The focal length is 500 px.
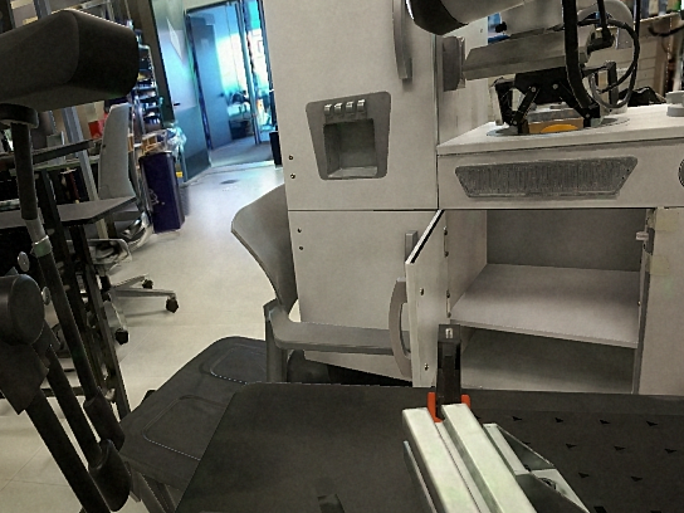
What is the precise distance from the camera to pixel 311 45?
77.4cm

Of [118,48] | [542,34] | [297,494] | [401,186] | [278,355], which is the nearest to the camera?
[118,48]

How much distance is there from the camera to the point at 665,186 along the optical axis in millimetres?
659

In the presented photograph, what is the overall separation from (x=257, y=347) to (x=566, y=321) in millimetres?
872

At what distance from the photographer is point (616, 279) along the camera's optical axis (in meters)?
0.943

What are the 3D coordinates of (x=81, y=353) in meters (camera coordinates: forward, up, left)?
(0.273, -0.059, 0.157)

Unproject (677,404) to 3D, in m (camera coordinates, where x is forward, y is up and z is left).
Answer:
(0.404, -0.104, -0.223)

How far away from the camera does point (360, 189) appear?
814 mm

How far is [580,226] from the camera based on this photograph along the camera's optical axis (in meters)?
0.985

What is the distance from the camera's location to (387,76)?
0.744 meters

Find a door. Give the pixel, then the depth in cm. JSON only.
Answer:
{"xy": [428, 311], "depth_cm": 64.3}

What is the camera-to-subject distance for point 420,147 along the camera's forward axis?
0.756m

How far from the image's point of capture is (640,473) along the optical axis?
0.327 metres

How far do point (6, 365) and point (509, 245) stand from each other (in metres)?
0.955

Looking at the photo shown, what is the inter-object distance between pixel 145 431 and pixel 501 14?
3.460 feet

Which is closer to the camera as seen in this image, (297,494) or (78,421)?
(78,421)

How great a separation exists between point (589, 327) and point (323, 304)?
1.276ft

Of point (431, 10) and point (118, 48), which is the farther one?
point (431, 10)
